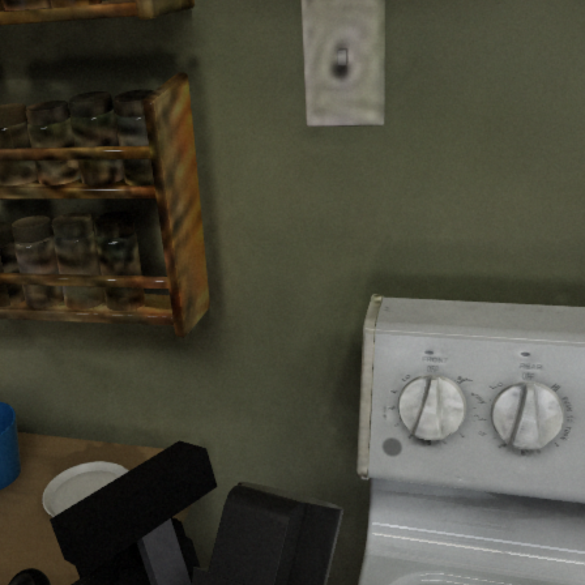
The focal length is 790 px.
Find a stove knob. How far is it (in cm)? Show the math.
Pixel: (532, 419)
Opposite edges: (526, 381), (526, 448)
Size in the image = 448 - 381 = 67 px
Physical size: about 5.2 cm
Distance from the camera = focal length * physical size / size in the image = 790 * 5.2 / 67 = 61.3 cm
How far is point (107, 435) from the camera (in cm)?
98.0
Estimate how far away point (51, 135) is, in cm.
73.8
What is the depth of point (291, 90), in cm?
70.0
